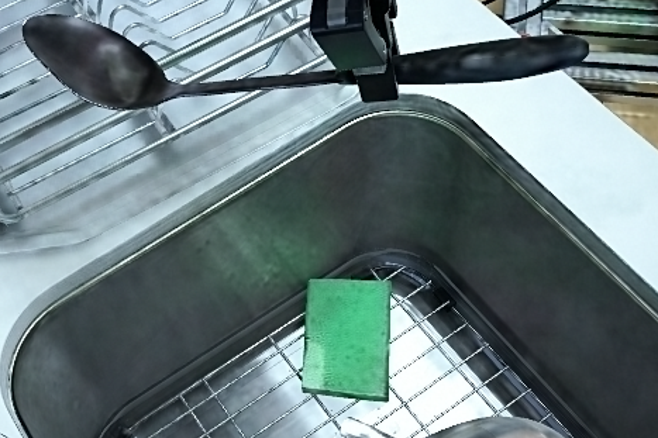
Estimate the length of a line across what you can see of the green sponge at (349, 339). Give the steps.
True span ≈ 7.7 cm
Endpoints: (304, 338), (389, 341)
Span in pixels = sqrt((389 - 304)^2 + (341 - 338)^2) = 85 px
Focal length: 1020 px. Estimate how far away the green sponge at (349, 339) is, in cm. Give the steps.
Distance from the camera = focal length * true span / span in pixels = 1020 * 7.7 / 85 = 92.4 cm
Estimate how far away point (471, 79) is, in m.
0.567
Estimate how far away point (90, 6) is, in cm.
92.2
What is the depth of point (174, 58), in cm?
70.5
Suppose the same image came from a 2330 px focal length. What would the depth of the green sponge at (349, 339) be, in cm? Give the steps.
Distance from the camera = focal length * true span / span in pixels = 2330 * 7.7 / 85 = 211.1 cm
